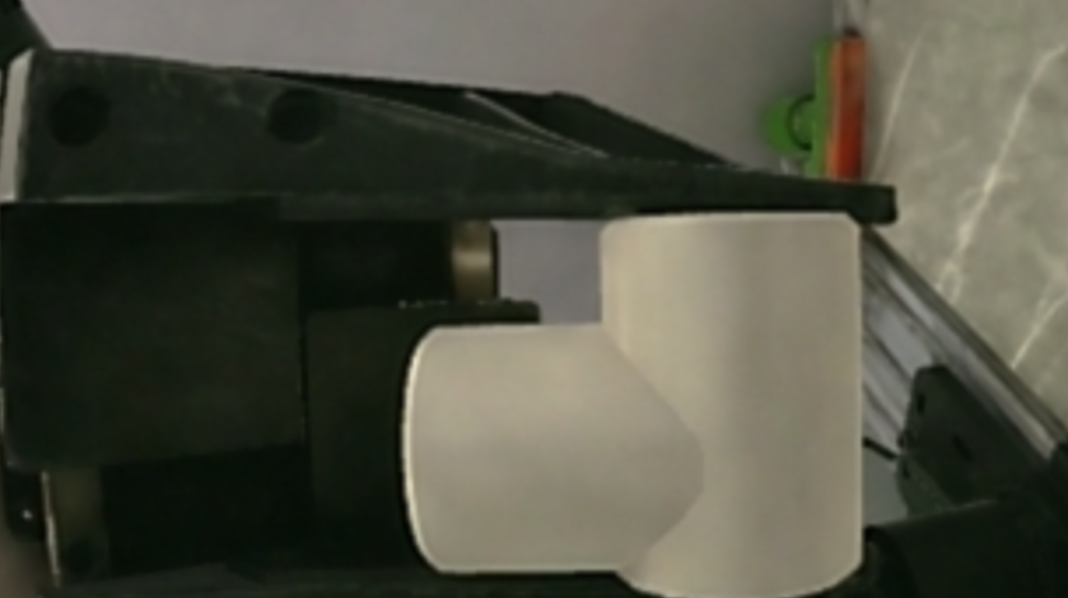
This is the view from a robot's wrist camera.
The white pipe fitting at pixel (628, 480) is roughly 2.2 inches across.
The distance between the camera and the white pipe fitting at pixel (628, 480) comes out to 4.8 inches.
